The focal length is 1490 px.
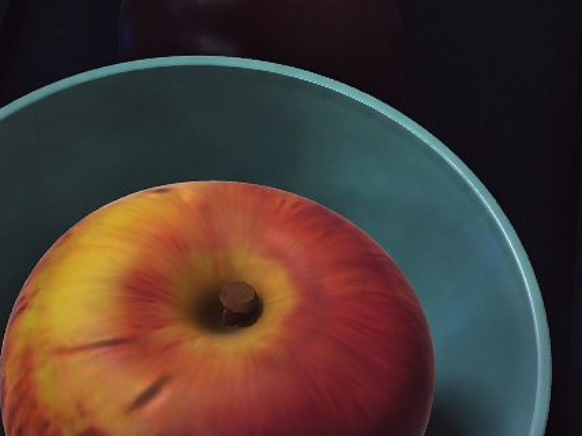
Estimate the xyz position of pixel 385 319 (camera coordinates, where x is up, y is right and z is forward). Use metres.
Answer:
(-0.016, 0.015, 0.238)

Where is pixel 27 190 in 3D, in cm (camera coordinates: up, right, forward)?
(0.5, -5.2, 29.2)

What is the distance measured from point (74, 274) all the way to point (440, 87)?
0.482 feet

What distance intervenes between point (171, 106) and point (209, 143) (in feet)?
0.041

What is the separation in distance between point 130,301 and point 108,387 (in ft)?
0.051

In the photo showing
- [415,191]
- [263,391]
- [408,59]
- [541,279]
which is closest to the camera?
[263,391]

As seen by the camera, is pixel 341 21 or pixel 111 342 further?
pixel 341 21

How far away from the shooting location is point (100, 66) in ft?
1.185

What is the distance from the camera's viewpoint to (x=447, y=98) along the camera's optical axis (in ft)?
1.186

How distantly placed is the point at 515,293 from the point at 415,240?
0.032 meters

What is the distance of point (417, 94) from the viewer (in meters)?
0.362

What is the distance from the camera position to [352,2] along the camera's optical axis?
0.309 meters

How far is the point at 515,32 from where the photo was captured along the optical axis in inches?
14.73

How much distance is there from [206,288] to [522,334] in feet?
0.193

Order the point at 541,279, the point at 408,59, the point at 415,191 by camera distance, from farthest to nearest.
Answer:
the point at 408,59 → the point at 541,279 → the point at 415,191

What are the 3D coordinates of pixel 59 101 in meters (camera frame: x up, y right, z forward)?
(0.022, -0.044, 0.283)

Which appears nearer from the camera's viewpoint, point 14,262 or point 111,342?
point 111,342

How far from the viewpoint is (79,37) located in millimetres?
366

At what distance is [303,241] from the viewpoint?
24.5cm

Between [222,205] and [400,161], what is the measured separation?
0.164 ft

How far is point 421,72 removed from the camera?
1.199ft

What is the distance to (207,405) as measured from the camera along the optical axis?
0.740 feet

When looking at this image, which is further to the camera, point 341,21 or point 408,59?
point 408,59
